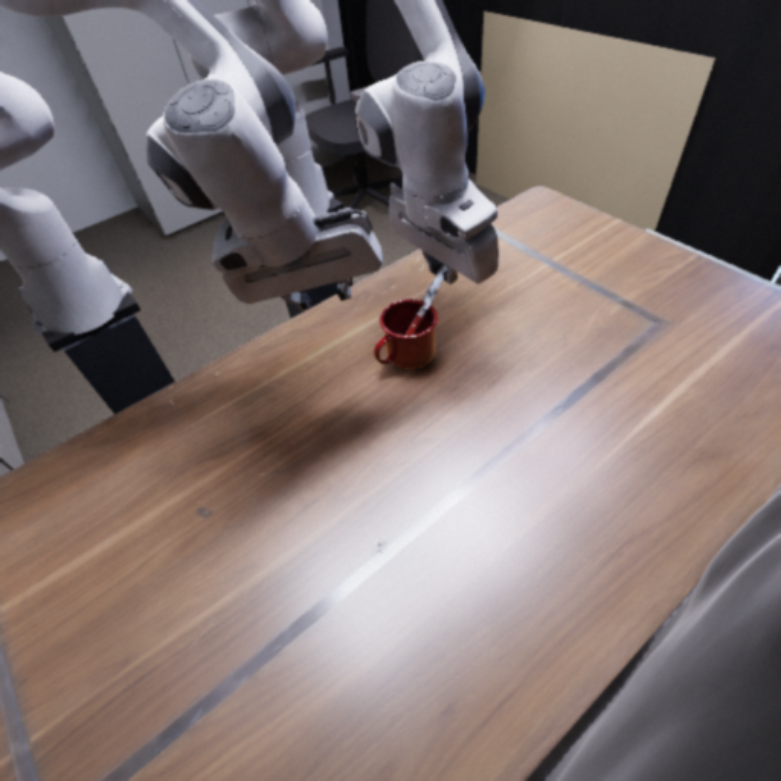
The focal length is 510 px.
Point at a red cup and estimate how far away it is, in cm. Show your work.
Location: (421, 342)
Opposite edges: (402, 367), (408, 299)
Apparent span = sqrt((408 - 402)^2 + (367 - 299)^2) = 68 px
True span: about 11.2 cm
Depth = focal length * true span / apparent span = 510 * 11.2 / 68 = 84.0 cm
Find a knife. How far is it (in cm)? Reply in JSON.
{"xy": [417, 322], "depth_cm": 82.3}
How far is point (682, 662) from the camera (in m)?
0.303
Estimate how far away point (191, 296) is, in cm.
246.7
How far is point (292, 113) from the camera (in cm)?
58.4
